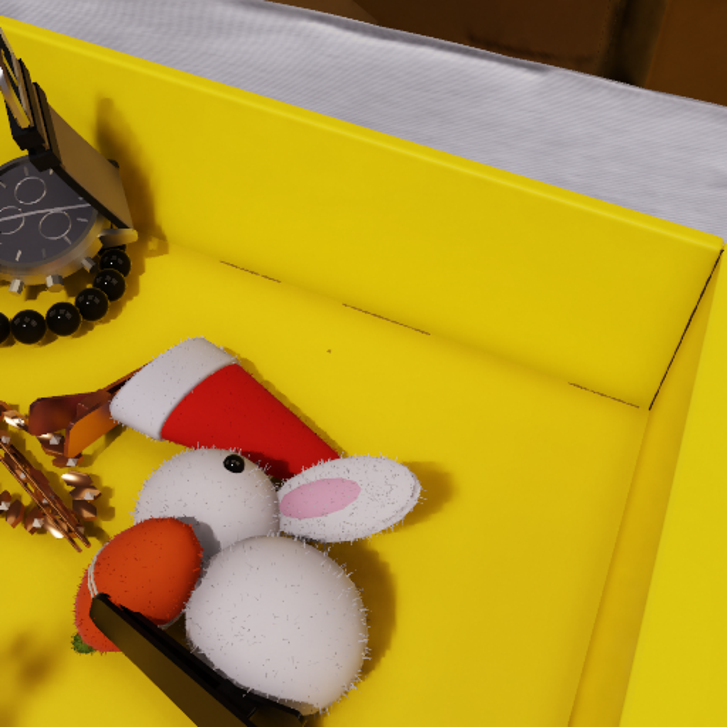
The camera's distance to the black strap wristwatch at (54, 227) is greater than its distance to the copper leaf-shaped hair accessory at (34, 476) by 4.6 cm.
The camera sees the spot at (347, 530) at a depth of 19.5 cm.
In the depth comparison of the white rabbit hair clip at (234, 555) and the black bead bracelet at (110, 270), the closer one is the white rabbit hair clip.
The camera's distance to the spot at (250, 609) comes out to 17.5 cm.
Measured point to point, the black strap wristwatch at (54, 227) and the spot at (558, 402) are 14.5 cm apart.
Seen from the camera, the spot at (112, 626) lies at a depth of 18.0 cm.
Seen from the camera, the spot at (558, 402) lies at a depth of 26.4 cm.
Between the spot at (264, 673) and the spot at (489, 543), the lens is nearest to the spot at (264, 673).
